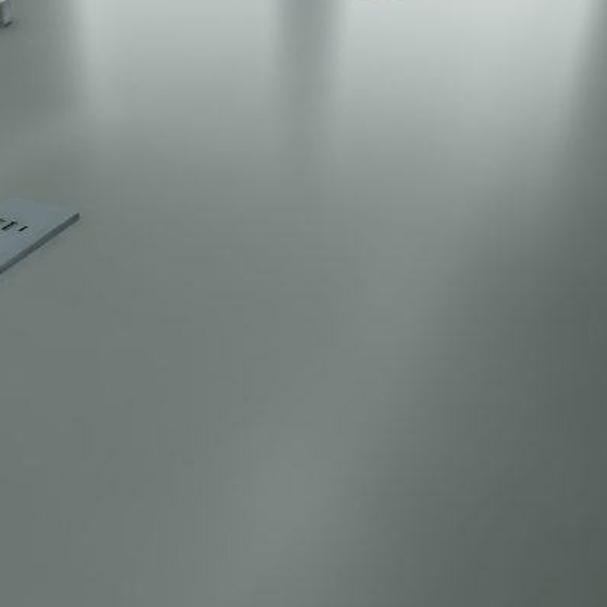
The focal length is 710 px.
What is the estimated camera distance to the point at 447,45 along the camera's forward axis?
93.6 cm

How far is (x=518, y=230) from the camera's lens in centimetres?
49.5

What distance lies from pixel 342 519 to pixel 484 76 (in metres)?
0.660

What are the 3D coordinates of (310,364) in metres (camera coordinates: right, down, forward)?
(0.003, 0.031, 0.354)

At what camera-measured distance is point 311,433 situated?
1.015 feet

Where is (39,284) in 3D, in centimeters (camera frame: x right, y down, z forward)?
(-15.4, -1.1, 41.0)

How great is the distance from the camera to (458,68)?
844 millimetres

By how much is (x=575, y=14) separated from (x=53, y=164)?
0.835 m

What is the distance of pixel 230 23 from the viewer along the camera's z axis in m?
1.020

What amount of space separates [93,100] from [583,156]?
0.445 meters

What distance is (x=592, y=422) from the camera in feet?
1.069

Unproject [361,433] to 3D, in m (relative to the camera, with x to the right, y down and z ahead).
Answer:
(0.025, 0.058, 0.311)

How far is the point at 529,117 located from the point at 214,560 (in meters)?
0.572

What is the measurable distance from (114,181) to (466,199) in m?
0.257

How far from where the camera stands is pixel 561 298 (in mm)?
421

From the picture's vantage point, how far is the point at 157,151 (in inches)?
23.65

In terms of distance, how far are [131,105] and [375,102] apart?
23.3 centimetres

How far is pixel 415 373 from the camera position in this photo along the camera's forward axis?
1.154 ft
